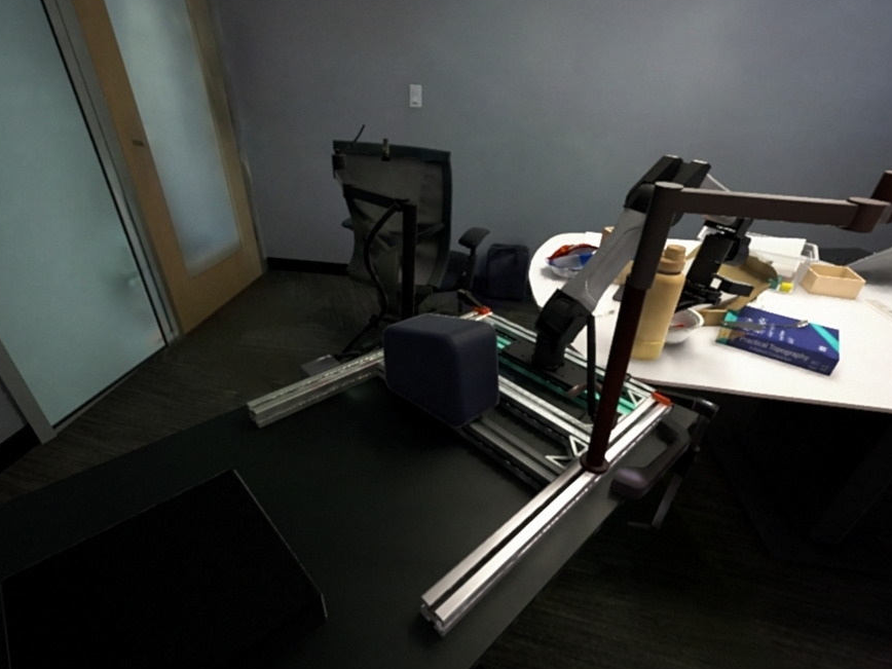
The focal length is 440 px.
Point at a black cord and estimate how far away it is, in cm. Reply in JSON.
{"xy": [381, 291], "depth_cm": 92.4}
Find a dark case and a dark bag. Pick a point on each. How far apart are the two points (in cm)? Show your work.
Dark case: at (423, 372), depth ≈ 73.8 cm
Dark bag: at (503, 286), depth ≈ 301.4 cm
Gap in the image plane ≈ 66.4 cm
Depth gap = 301.4 - 73.8 = 227.6 cm
Total distance = √(gap in the image plane² + depth gap²) = √(66.4² + 227.6²) = 237.1 cm
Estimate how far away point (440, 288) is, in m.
2.094
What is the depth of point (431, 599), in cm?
49.6
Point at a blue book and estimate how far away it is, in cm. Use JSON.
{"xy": [794, 348], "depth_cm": 102.4}
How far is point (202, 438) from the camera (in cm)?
74.2
